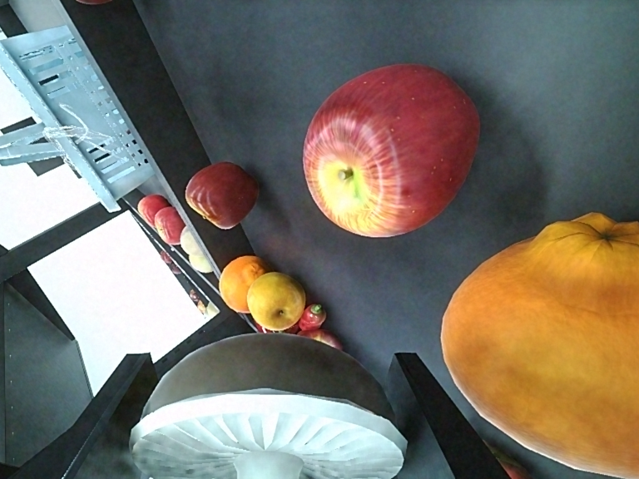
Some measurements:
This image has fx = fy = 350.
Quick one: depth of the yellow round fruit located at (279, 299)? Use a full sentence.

The z-distance from the camera to the yellow round fruit located at (279, 299) is 0.477 m.

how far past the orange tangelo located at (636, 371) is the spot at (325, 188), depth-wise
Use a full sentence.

With the orange tangelo located at (636, 371) set to zero depth, the spot at (325, 188) sits at 0.051 m.

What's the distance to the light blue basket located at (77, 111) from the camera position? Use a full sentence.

Seen from the camera, the light blue basket located at (77, 111) lies at a depth of 0.471 m.

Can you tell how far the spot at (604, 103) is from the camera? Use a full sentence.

The depth of the spot at (604, 103) is 0.141 m.

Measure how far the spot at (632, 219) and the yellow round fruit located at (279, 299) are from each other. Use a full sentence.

The distance of the spot at (632, 219) from the yellow round fruit located at (279, 299) is about 0.382 m.

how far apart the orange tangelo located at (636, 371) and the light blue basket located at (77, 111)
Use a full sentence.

The Euclidean distance from the orange tangelo located at (636, 371) to the light blue basket located at (77, 111) measures 0.615 m.

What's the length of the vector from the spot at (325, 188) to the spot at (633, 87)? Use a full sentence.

The straight-line distance between the spot at (325, 188) and the spot at (633, 87) is 0.117 m.

